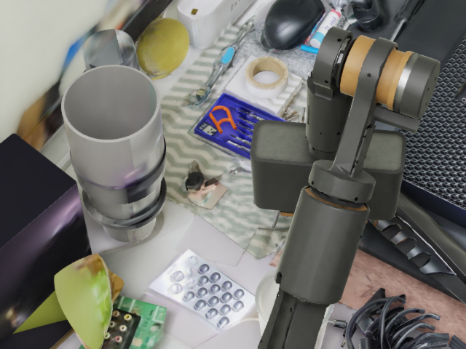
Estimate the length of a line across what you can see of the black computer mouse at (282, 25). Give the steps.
Actual size ~ 7.0 cm
Edges: (264, 25), (315, 25)
Size in the image = 315 - 264 = 51 px
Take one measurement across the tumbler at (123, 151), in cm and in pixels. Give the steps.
Actual size ~ 10.1 cm
Edges: (71, 162), (165, 144)
Size in the image = sqrt((165 - 71)**2 + (162 - 144)**2) = 96 px
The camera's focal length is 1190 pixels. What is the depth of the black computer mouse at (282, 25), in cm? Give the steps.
Distance = focal length * actual size / size in the image = 1190 * 7.0 / 51 = 163.3 cm
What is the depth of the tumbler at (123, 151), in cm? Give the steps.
Distance = focal length * actual size / size in the image = 1190 * 10.1 / 96 = 125.2 cm
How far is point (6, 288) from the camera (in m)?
1.245
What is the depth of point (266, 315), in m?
1.292
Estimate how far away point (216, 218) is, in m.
1.402
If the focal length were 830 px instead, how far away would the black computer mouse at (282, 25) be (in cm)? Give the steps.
Distance = focal length * actual size / size in the image = 830 * 7.0 / 51 = 113.9 cm
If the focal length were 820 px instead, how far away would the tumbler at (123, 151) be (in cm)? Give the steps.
Distance = focal length * actual size / size in the image = 820 * 10.1 / 96 = 86.3 cm
